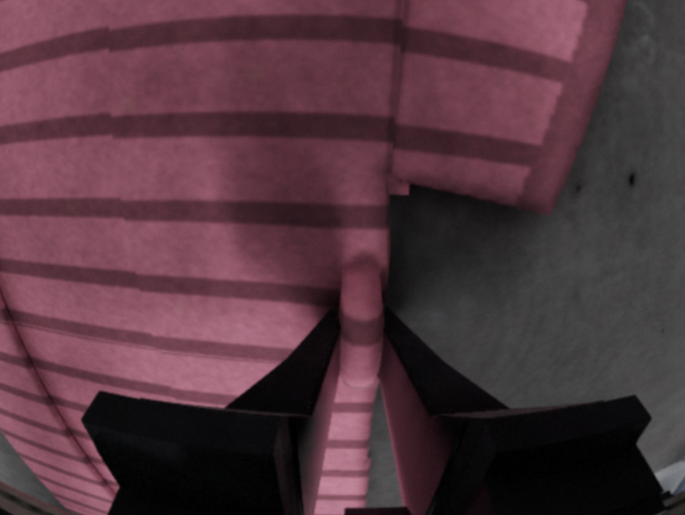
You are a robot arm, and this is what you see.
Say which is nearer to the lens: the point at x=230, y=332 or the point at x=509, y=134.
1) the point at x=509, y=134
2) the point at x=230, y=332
1
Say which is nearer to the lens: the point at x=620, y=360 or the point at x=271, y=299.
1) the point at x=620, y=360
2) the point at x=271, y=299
2
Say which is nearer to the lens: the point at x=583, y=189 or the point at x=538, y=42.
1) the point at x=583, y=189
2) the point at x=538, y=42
2
